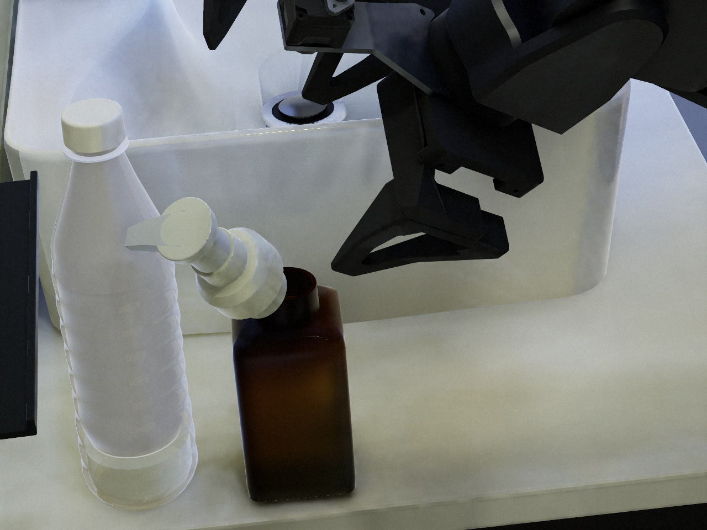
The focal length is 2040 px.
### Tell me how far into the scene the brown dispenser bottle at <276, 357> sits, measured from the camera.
103.3 cm

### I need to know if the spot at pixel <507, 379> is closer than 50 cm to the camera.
No

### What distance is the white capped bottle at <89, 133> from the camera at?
97.9 cm

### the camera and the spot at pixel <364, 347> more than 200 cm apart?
No

